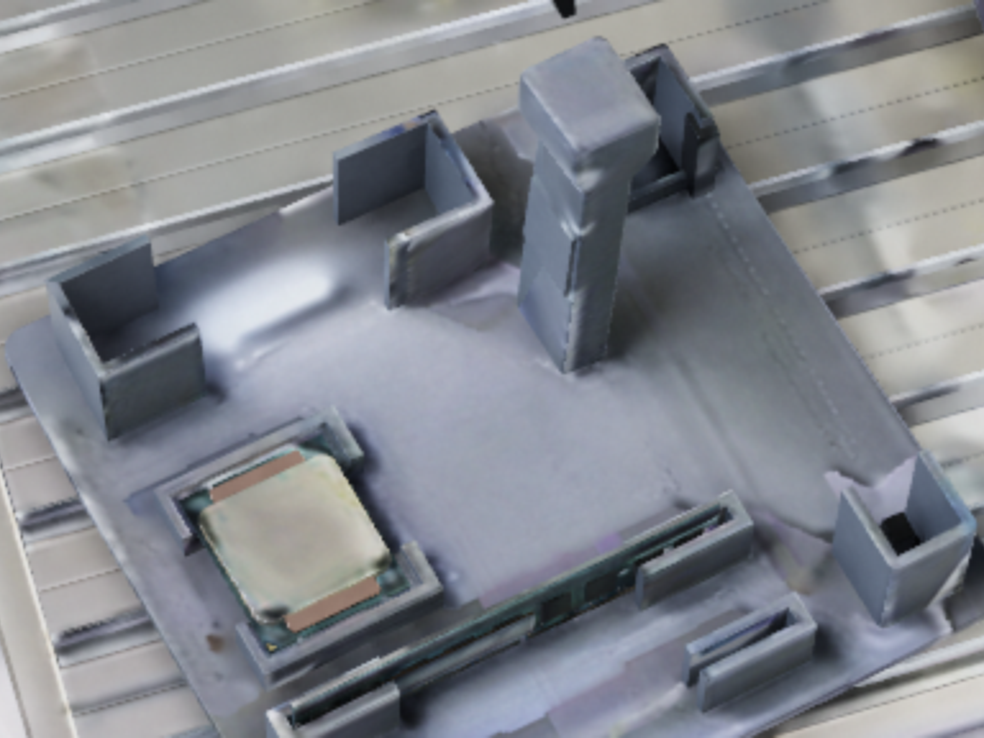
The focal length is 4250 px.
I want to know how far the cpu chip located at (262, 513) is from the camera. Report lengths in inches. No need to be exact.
About 47 inches from the camera.

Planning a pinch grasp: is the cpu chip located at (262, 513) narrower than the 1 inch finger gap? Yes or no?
no

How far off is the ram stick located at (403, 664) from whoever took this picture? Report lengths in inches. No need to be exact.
Around 46 inches.

